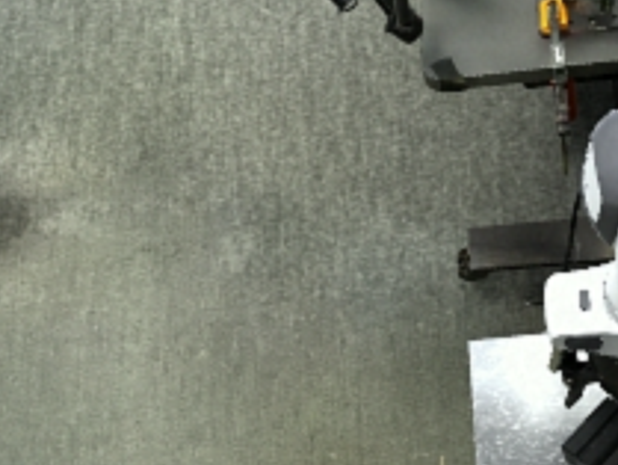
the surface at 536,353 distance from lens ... 1.3 m.
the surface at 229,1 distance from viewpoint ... 2.7 m.
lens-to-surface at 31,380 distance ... 2.4 m.
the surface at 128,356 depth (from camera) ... 2.4 m.
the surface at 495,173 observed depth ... 2.4 m.
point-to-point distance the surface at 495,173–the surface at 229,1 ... 0.7 m.
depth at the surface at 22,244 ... 2.6 m.
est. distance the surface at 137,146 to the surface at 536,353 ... 1.4 m.
